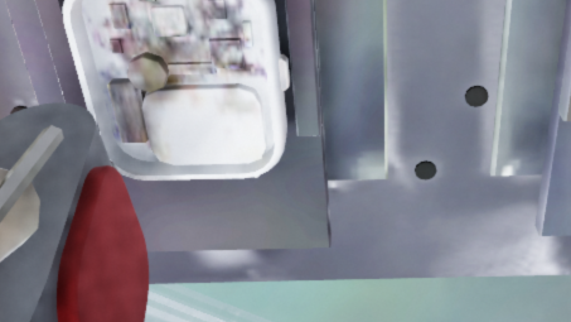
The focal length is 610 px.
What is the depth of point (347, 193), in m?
0.15
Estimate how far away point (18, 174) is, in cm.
6.3
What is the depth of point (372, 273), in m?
0.16
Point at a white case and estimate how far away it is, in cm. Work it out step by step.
Pixel: (212, 43)
Edge pixels: (74, 63), (287, 57)
Span in the image = √((287 - 74)² + (63 - 57)²) = 213 px
Real span ≈ 3.9 cm
Depth = focal length · real span / span in the image = 610 · 3.9 / 213 = 11.2 cm
